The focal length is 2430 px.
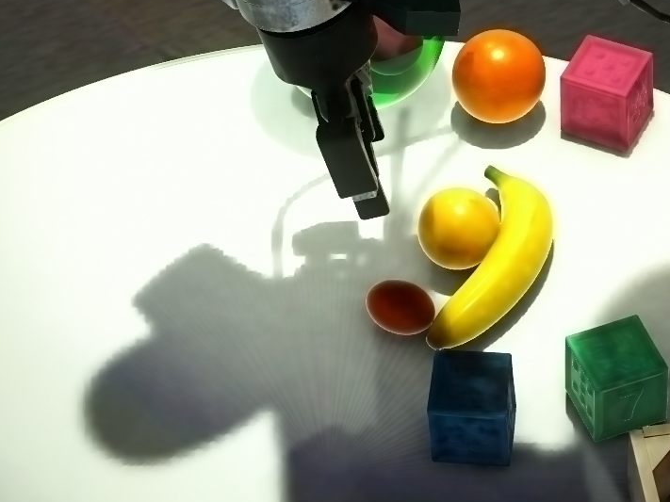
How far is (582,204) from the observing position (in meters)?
1.819

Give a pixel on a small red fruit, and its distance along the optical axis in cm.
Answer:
[404, 315], 170.5 cm

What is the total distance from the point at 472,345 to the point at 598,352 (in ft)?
0.381

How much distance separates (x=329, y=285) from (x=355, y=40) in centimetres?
23.4

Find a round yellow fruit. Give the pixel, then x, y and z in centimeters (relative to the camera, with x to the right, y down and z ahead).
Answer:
[452,220], at (8.4, -2.2, 174.0)

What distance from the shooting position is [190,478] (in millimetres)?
1657

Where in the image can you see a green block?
(634,388)

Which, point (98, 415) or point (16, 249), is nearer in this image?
point (98, 415)

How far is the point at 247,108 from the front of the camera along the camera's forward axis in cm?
191.7

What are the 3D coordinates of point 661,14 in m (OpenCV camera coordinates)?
(0.207, -0.150, 1.545)

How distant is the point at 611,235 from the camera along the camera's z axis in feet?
5.886

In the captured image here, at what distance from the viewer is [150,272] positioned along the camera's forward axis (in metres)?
1.797

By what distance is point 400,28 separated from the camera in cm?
157.4

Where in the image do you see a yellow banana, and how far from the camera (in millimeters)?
(457, 327), 1704 millimeters

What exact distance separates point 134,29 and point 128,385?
1.981m

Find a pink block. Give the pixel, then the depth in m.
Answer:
(614, 80), 1.834 m

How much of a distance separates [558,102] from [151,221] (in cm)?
33.3

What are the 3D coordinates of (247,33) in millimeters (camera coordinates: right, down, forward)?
(-130, -324, 3626)

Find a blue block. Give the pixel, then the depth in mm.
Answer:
[480,417], 1614 mm

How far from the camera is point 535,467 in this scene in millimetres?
1645

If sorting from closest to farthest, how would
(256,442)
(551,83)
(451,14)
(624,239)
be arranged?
(451,14) → (256,442) → (624,239) → (551,83)

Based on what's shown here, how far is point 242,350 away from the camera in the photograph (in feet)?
5.698
